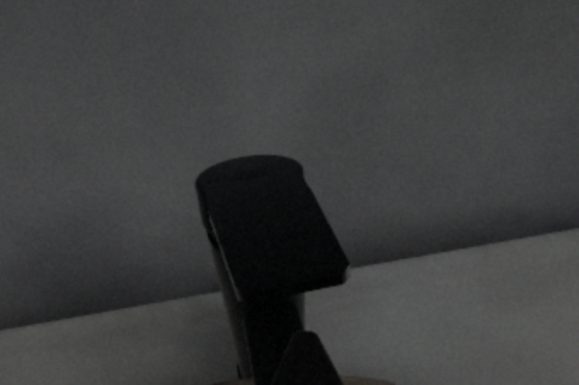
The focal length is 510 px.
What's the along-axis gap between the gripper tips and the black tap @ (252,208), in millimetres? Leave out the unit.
66
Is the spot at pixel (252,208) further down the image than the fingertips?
no
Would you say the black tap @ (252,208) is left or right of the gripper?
left
